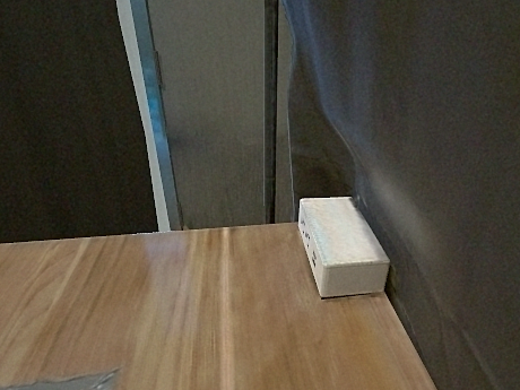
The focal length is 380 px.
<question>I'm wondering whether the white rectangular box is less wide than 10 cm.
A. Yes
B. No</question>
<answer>A</answer>
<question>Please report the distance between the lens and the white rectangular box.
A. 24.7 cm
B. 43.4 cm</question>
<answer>B</answer>
